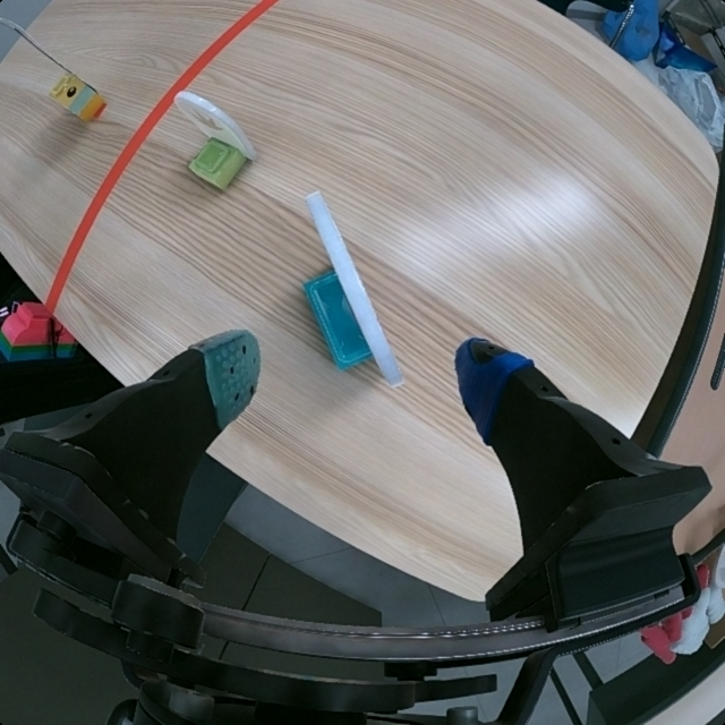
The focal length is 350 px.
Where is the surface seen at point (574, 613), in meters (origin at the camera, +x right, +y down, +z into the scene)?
(0.034, 0.040, 0.039)

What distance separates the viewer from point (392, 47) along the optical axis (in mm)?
232

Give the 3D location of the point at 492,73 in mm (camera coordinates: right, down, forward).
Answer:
(119, -266, 231)

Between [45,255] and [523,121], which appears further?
[45,255]

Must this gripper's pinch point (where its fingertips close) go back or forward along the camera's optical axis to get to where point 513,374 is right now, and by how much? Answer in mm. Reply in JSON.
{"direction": "back", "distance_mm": 37}

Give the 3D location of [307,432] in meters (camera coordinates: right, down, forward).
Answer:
(-0.041, 0.052, 0.258)

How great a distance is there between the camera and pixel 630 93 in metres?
0.22

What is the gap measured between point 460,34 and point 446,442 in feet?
1.25

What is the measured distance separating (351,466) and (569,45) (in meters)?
0.48

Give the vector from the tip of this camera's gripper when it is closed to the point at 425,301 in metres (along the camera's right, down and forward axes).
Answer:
(0.046, -0.034, 0.125)

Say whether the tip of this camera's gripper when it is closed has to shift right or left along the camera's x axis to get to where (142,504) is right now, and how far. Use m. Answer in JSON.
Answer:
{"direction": "left", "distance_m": 0.054}

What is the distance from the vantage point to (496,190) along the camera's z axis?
0.24m

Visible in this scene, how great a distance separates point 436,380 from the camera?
0.827ft

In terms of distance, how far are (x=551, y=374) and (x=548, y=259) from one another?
0.296ft

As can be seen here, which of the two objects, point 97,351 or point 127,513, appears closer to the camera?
point 127,513

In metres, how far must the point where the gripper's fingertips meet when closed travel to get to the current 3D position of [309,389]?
0.14

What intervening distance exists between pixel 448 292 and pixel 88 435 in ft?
0.77

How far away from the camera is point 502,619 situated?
0.06 metres

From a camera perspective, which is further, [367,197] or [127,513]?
[367,197]

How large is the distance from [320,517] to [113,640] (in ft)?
0.82

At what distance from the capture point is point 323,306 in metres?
0.23

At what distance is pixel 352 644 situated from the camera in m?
0.05

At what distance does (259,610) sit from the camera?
755 millimetres

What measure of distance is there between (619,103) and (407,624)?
1.52m

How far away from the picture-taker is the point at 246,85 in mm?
239
